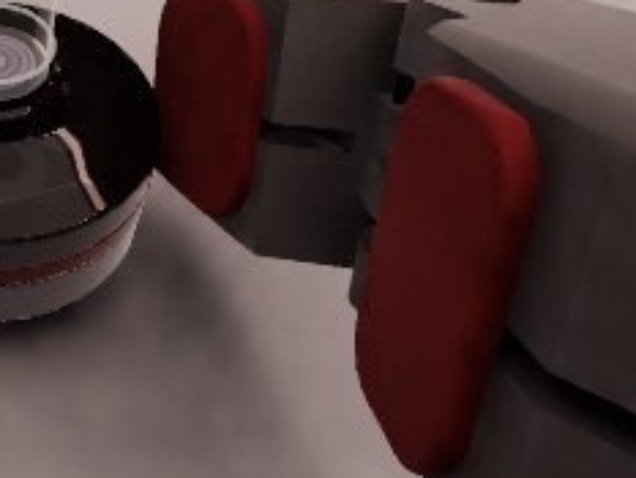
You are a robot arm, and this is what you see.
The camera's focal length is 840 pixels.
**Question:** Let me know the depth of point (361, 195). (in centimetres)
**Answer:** 11.1 cm, roughly.

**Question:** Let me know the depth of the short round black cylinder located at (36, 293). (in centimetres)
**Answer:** 11.9 cm, roughly.

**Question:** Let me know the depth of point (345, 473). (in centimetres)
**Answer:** 14.1 cm, roughly.

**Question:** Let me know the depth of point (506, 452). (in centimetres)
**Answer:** 6.7 cm, roughly.

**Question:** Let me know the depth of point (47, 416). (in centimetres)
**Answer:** 12.8 cm, roughly.

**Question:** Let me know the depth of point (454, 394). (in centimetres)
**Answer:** 6.9 cm, roughly.

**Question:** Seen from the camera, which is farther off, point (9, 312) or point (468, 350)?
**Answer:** My answer is point (9, 312).

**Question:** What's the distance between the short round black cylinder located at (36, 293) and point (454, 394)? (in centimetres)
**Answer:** It comes to 7.1 cm.

